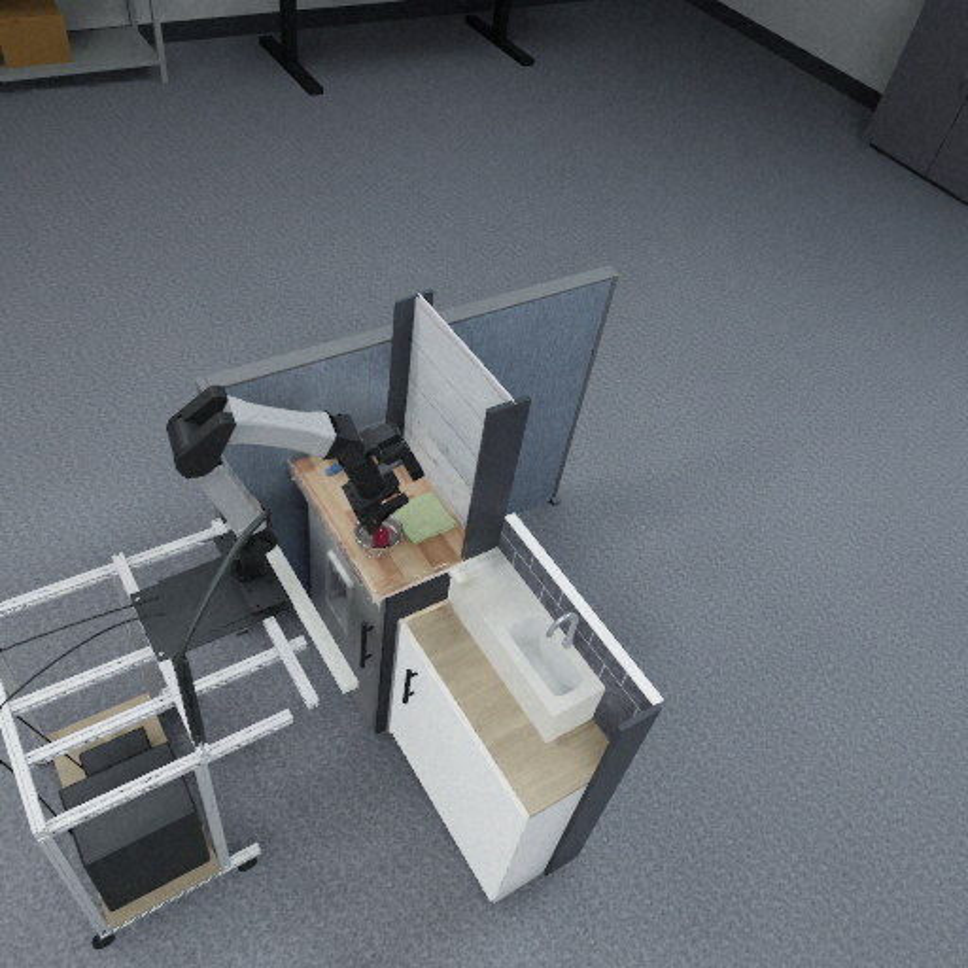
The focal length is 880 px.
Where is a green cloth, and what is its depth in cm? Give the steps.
Position in the image: (430, 520)
Endpoints: (403, 526), (444, 508)
Size in pixels = √((444 − 403)² + (526 − 508)²) = 45 px
Real size ≈ 9.8 cm
Distance = focal length × real size / size in pixels = 880 × 9.8 / 45 = 191.6 cm
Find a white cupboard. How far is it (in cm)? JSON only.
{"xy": [464, 772], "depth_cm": 175.4}
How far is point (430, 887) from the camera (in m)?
1.919
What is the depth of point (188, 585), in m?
1.650
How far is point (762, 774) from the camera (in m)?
2.203
